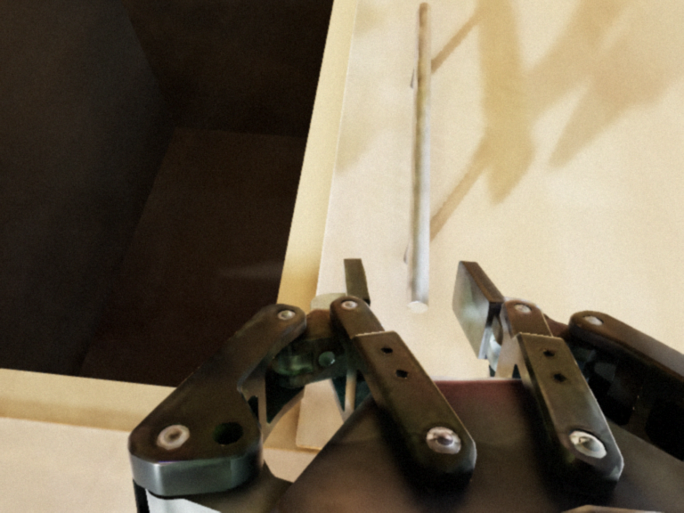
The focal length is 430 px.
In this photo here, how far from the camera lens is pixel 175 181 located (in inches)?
32.39

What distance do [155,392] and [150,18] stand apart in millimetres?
686

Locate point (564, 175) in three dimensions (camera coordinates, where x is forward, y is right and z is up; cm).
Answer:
(24.7, 12.7, 4.6)

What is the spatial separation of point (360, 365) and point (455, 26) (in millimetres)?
295

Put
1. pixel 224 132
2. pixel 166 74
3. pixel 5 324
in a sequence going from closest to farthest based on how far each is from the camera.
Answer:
pixel 5 324 < pixel 166 74 < pixel 224 132

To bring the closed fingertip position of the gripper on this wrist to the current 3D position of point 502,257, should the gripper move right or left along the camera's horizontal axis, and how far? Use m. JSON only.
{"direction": "right", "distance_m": 0.056}

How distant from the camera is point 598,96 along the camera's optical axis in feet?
0.913

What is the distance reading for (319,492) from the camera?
0.072 m

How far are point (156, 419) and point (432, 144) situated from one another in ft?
0.718

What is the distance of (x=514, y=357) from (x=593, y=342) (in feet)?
0.096

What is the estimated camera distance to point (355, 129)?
26.0cm

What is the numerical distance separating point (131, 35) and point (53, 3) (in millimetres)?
178

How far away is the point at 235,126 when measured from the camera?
87.1 centimetres

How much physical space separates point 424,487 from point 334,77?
11.47 inches

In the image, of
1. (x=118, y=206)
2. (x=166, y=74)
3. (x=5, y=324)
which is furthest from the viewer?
(x=166, y=74)

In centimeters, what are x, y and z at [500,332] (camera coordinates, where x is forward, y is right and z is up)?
(13.0, 4.8, -2.3)

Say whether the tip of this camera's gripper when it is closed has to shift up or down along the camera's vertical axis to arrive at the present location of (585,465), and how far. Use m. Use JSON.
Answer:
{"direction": "down", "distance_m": 0.024}

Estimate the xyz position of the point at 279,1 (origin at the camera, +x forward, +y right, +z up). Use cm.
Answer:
(63.7, -9.3, 37.8)

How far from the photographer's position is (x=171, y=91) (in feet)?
2.654

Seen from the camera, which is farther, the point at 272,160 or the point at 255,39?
the point at 272,160

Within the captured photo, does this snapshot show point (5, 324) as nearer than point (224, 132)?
Yes

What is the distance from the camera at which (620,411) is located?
0.399 feet

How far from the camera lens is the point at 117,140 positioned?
0.686 m

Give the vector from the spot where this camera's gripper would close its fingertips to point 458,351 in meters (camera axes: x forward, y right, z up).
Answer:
(0.022, 0.027, -0.033)

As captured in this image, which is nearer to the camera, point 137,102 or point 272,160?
point 137,102

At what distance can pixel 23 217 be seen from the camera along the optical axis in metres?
0.512

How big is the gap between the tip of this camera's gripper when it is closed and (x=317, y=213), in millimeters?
95
